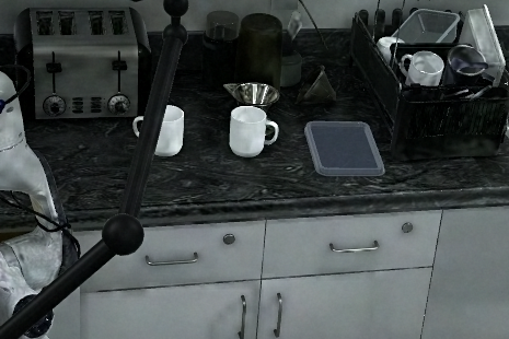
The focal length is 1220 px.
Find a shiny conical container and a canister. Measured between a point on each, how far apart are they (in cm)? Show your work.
Shiny conical container: pixel (255, 89), depth ≈ 280.3 cm
Canister: pixel (262, 65), depth ≈ 280.6 cm
Difference across the image ≈ 5.8 cm
Depth difference = 280.6 - 280.3 = 0.3 cm
Distance = √(difference across the image² + depth difference²) = √(5.8² + 0.3²) = 5.8 cm
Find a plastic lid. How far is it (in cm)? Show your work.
Pixel: (332, 158)
Edge pixels: (310, 148), (377, 148)
Size in pixels = 377 - 310 = 67 px
Actual size ≈ 15.2 cm
Distance from the camera = focal length × actual size / size in pixels = 1220 × 15.2 / 67 = 276.8 cm
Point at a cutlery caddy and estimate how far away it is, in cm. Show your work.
Pixel: (426, 121)
Edge pixels: (395, 122), (507, 116)
Size in pixels = √((507 - 395)² + (122 - 116)²) = 112 px
Actual size ≈ 25.9 cm
Distance from the camera = focal length × actual size / size in pixels = 1220 × 25.9 / 112 = 282.1 cm
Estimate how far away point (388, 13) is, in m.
3.089
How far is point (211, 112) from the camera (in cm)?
284.1
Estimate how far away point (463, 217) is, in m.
2.718
